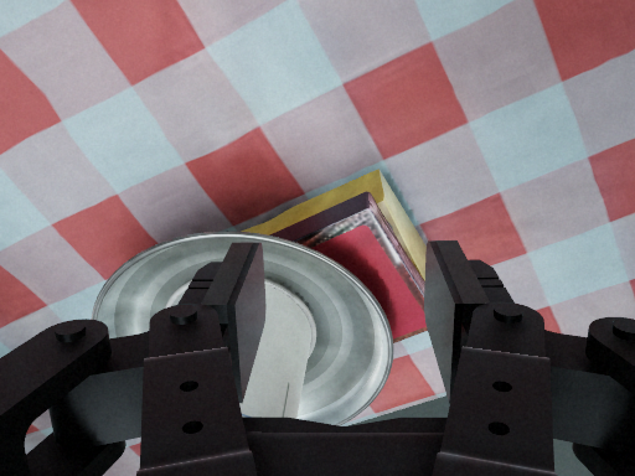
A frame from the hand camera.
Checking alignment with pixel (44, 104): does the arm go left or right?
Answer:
Left.
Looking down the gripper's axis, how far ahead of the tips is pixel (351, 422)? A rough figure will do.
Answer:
20 centimetres.
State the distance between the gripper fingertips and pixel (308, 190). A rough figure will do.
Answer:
15 centimetres.
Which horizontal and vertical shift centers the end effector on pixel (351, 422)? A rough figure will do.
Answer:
Right by 1 centimetre, down by 18 centimetres.
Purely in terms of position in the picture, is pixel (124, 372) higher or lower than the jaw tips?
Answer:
In the picture, pixel (124, 372) appears lower than the jaw tips.
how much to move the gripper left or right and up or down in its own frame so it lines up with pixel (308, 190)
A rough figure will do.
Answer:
Move the gripper 2 centimetres to the left and 2 centimetres down.
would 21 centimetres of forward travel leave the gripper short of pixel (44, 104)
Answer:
No.
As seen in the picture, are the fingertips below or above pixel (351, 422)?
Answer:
The fingertips appear above pixel (351, 422) in the picture.
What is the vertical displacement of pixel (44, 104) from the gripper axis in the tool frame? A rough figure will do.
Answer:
Up by 2 centimetres.
